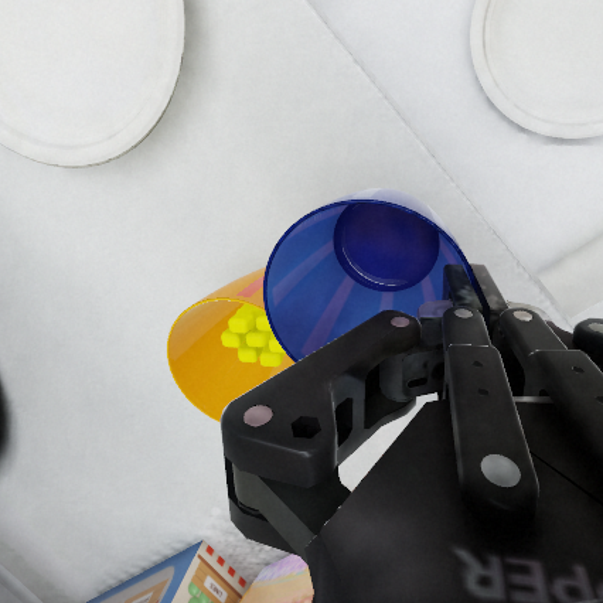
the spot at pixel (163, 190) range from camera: 0.29 m
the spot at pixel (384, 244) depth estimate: 0.21 m
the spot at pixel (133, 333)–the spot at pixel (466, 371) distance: 0.31 m
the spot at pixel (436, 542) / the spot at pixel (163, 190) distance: 0.28 m
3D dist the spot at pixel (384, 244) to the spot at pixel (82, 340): 0.28 m
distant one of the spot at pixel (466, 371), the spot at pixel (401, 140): the spot at pixel (401, 140)
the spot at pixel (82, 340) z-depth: 0.39 m
